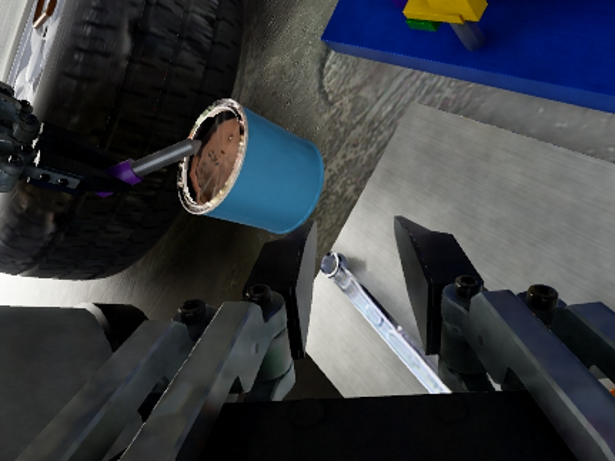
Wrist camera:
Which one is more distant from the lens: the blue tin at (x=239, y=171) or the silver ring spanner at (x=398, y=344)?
blue tin
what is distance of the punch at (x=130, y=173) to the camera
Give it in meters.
0.278
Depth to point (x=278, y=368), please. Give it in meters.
0.079
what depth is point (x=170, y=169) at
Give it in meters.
0.431
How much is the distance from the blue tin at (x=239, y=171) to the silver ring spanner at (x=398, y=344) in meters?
0.163
